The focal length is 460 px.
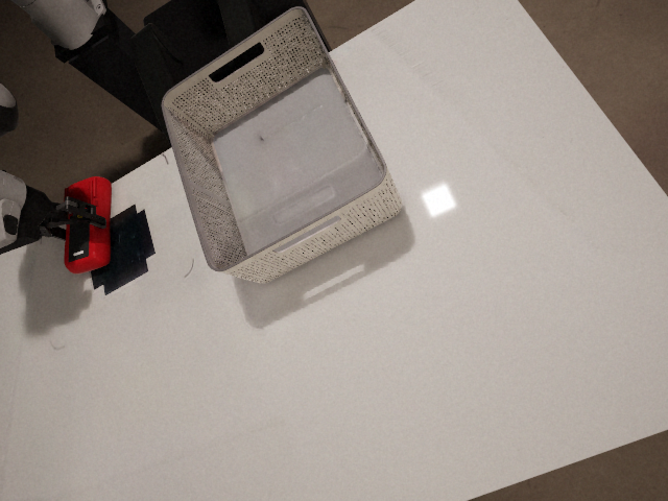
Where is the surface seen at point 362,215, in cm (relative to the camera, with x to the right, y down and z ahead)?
(4.2, -5.1, 67.2)

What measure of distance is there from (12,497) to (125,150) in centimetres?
157.3

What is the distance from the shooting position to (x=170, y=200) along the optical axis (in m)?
0.898

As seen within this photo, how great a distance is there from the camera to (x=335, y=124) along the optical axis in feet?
2.653

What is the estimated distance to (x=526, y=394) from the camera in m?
0.599

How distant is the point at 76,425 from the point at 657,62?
1782mm

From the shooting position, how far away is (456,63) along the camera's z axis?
764mm

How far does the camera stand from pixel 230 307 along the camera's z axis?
0.788 m

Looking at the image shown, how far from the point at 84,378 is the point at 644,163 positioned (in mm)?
1521

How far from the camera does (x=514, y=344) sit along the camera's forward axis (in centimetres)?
62.0

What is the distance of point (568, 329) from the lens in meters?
0.602

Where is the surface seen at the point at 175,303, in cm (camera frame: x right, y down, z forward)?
(-28.6, 9.5, 82.9)

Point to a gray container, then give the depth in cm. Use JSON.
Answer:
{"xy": [313, 159], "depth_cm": 80.5}

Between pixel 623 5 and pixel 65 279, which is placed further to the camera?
pixel 623 5

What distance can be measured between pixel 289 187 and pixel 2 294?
69.6cm

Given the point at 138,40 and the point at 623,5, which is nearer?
the point at 138,40

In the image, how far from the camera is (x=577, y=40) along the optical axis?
1.490 metres

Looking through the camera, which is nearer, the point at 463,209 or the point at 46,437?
the point at 463,209
